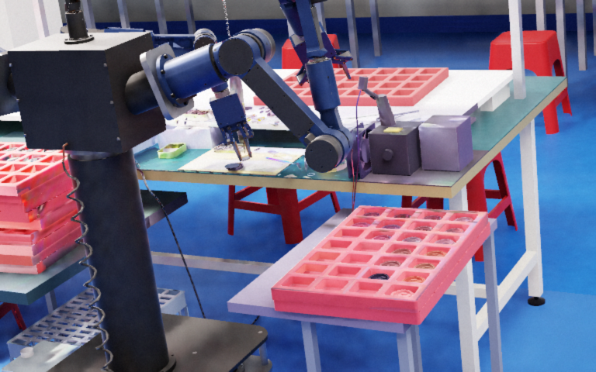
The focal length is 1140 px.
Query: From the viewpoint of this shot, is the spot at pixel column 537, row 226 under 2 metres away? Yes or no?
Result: no
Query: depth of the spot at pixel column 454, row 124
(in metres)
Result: I'd estimate 2.98 metres.
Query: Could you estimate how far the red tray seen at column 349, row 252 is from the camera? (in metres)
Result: I'd estimate 2.73 metres.
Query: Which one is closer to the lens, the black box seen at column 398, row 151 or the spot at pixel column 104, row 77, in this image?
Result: The spot at pixel column 104, row 77.
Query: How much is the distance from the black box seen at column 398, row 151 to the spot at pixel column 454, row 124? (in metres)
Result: Best guess: 0.16 metres.
